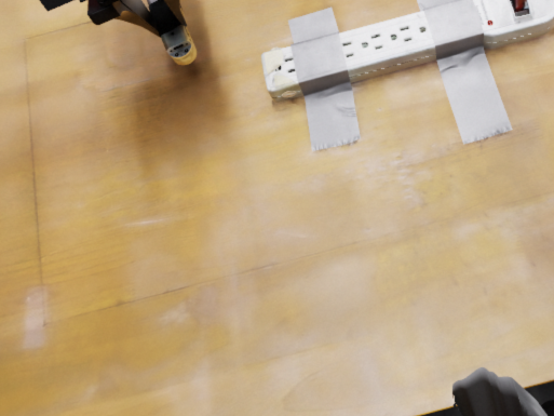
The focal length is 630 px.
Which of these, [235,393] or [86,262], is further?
[86,262]

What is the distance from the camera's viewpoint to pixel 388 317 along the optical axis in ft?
1.758

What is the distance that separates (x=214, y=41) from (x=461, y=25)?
0.253 meters

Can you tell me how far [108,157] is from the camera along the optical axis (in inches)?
25.70

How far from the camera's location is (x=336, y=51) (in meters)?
0.588

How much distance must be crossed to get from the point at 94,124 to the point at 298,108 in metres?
0.204

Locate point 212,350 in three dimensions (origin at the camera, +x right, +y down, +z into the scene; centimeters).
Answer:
(-5.1, 12.0, 57.0)

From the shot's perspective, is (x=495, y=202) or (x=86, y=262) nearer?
(x=495, y=202)

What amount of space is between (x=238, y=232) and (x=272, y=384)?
0.136 meters

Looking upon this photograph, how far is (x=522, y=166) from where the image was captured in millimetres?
538

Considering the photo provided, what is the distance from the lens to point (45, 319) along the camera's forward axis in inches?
24.42

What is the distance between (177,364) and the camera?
1.887ft

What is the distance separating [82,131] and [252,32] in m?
0.192

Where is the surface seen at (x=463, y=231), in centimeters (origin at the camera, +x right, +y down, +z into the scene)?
(16.4, 2.1, 53.7)

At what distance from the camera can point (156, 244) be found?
61.3 cm

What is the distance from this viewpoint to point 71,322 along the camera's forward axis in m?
0.613
